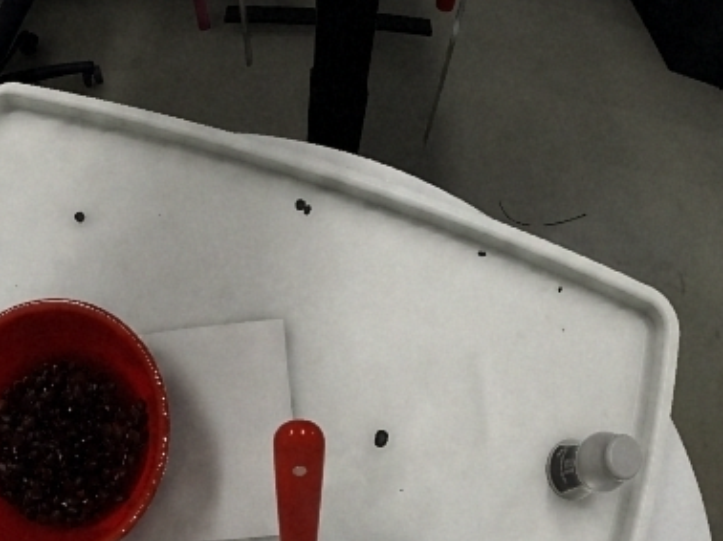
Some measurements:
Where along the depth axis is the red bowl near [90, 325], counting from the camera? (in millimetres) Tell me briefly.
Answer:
298 mm from the camera.
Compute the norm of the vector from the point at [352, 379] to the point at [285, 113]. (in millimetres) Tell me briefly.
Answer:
Somewhere around 1167 mm.
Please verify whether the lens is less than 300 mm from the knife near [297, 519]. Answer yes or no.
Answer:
yes
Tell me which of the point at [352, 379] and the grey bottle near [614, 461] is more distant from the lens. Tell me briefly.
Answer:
That would be the point at [352, 379].
